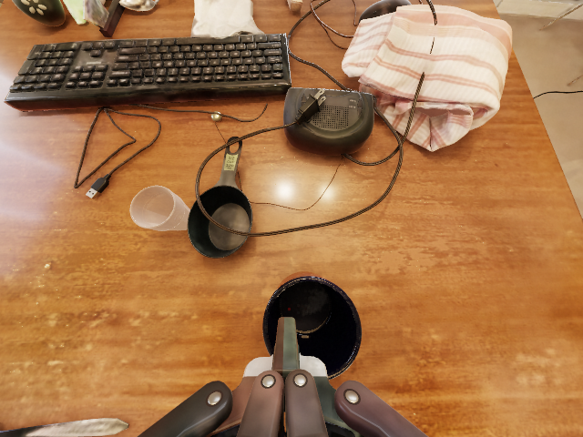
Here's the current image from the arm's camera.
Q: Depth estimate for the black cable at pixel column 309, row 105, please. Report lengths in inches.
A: 9.8
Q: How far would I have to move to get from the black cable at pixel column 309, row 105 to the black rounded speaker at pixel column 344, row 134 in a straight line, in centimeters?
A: 6.1
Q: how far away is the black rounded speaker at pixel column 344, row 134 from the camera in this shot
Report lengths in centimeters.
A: 26.5
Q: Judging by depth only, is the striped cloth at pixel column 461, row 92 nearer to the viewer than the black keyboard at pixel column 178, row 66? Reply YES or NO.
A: YES.
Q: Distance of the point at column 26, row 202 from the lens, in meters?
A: 0.284
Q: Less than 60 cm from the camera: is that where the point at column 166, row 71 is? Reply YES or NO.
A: YES.
